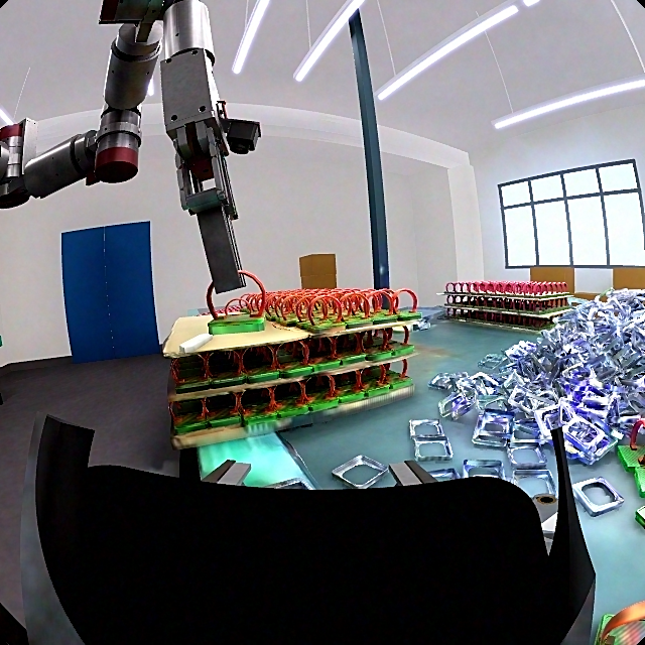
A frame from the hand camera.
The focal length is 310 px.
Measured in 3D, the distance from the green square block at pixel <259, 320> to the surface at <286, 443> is 19.1 cm.
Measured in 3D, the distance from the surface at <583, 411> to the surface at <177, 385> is 49.1 cm.
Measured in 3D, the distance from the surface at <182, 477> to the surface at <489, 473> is 129.5 cm.
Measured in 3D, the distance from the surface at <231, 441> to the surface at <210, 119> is 35.0 cm.
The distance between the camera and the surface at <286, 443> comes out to 35.4 cm.
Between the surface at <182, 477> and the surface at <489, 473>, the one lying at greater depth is the surface at <182, 477>.
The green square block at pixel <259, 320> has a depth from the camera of 23.4 cm.
